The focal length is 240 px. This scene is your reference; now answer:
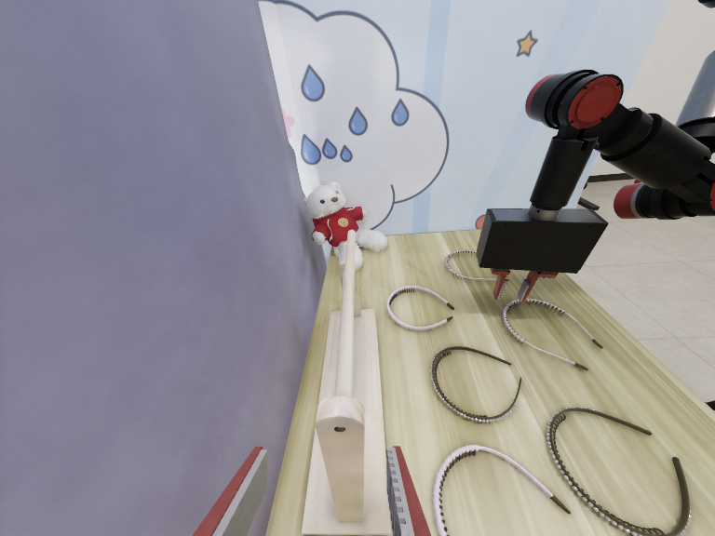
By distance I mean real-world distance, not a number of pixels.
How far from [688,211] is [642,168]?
0.148m

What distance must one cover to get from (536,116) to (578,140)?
0.069 metres

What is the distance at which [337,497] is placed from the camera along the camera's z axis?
220mm

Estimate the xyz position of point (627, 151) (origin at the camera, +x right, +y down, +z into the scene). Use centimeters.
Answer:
(34.4, -14.9, 30.3)

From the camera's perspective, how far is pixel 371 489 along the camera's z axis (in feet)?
0.963

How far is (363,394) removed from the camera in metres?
0.386

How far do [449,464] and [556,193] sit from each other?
37.3cm

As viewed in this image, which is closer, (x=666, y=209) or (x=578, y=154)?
(x=578, y=154)

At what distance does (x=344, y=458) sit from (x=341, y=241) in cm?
57.6

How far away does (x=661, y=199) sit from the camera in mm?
372

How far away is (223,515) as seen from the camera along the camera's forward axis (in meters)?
0.082

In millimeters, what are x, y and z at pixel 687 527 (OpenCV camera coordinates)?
(343, 269, 246)

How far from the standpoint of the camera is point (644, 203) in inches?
15.58

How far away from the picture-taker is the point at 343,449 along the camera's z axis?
16.0 cm

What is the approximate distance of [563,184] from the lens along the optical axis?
29.8 centimetres

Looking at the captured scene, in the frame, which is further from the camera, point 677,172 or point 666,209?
point 666,209

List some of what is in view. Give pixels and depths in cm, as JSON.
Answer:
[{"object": "wooden rack", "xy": [344, 488], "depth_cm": 20.5}, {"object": "white teddy bear", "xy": [322, 205], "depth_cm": 67.9}, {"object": "black headband", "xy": [685, 505], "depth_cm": 25.9}, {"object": "lilac headband", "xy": [434, 326], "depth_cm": 48.0}]

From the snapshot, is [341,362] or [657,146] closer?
[341,362]
